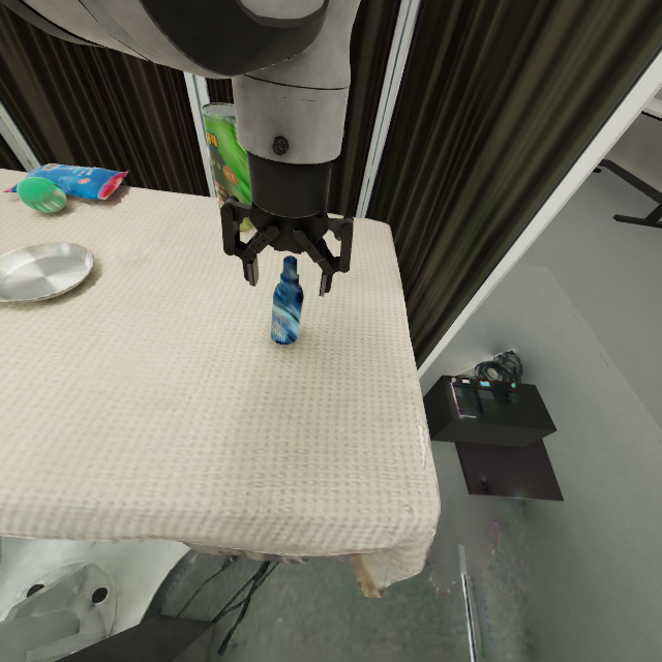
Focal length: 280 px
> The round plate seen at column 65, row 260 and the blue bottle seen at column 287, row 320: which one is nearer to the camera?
The blue bottle.
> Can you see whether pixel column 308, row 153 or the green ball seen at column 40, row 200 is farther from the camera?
The green ball seen at column 40, row 200.
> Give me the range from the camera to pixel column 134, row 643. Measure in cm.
Approximately 48.5 cm.
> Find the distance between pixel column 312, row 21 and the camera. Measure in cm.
Approximately 13.5 cm.
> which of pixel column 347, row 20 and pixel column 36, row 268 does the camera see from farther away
Pixel column 36, row 268.
